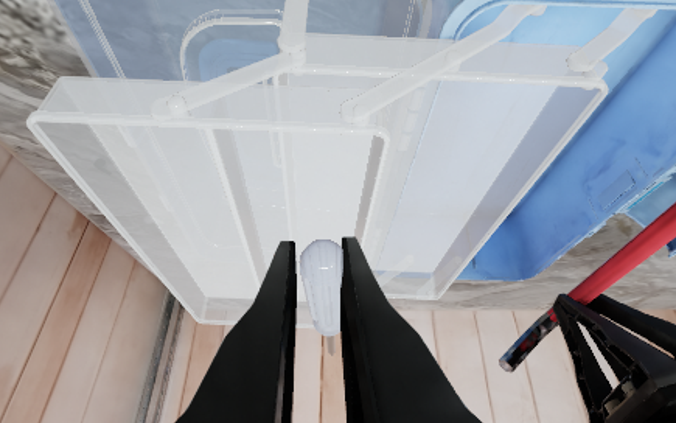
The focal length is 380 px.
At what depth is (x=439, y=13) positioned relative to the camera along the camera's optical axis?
18.2 cm

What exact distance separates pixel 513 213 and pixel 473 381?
1.273 ft

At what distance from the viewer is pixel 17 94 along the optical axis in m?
0.27

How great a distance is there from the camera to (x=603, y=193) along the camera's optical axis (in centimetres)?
27.3

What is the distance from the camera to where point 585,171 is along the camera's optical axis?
29.1 centimetres

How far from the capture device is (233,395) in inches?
2.60

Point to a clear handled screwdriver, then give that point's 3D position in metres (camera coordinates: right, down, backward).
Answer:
(313,269), at (-0.008, 0.017, -0.112)

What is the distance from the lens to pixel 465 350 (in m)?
0.67

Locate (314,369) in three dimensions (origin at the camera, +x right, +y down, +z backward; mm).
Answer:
(-44, 279, -664)

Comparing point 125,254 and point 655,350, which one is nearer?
point 655,350

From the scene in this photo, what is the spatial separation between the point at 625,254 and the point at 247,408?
223 millimetres

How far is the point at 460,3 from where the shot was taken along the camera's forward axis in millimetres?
146

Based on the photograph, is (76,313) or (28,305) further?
(76,313)

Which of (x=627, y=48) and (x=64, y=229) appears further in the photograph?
(x=64, y=229)

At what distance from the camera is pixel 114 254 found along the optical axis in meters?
0.56

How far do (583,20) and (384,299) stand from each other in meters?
0.22

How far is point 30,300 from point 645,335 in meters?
0.56

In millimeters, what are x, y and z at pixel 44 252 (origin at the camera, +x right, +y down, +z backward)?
(-349, 49, -432)
